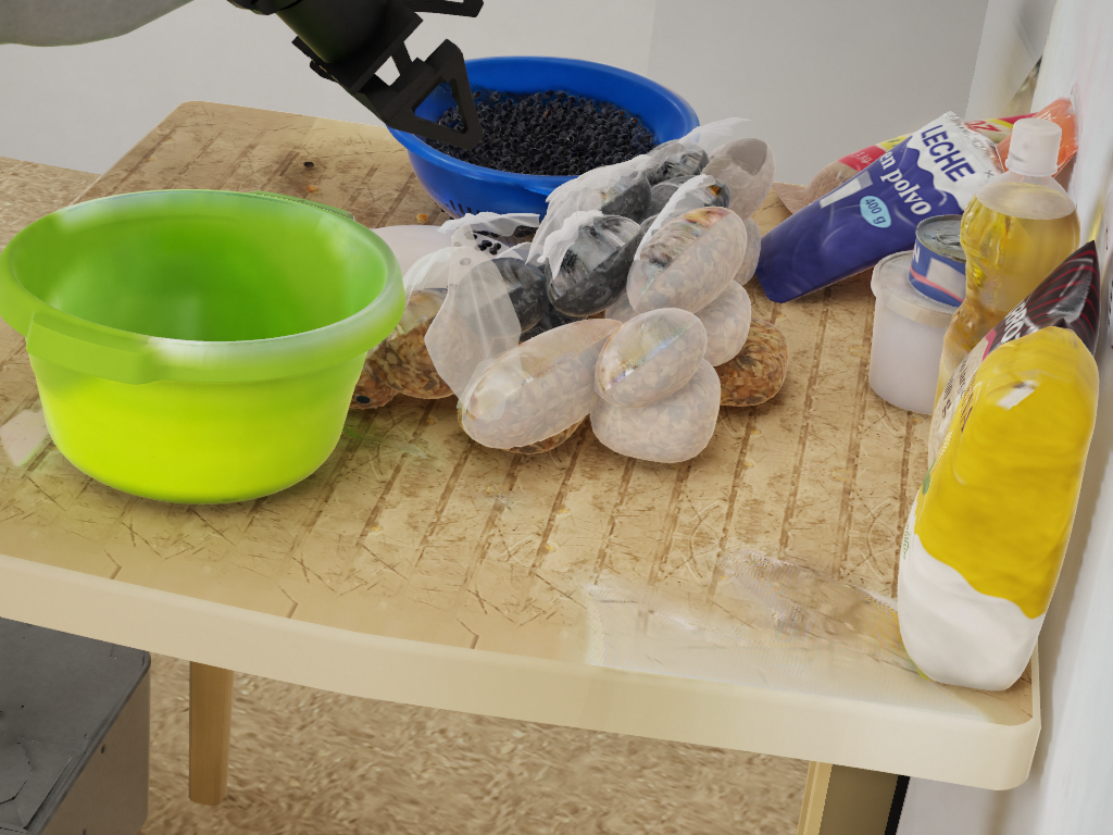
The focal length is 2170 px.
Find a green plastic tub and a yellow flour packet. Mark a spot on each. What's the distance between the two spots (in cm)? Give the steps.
Green plastic tub: pixel (139, 382), depth ~ 129.6 cm
Yellow flour packet: pixel (1007, 488), depth ~ 123.0 cm
Offset across the image ~ 50.8 cm
Depth offset = 129.6 - 123.0 = 6.6 cm
Distance = sqrt(offset across the image**2 + depth offset**2) = sqrt(50.8**2 + 6.6**2) = 51.2 cm
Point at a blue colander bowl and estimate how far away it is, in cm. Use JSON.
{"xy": [648, 109], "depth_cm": 185.1}
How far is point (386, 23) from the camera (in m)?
1.40
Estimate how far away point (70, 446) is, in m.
1.39
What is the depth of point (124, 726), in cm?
206.9
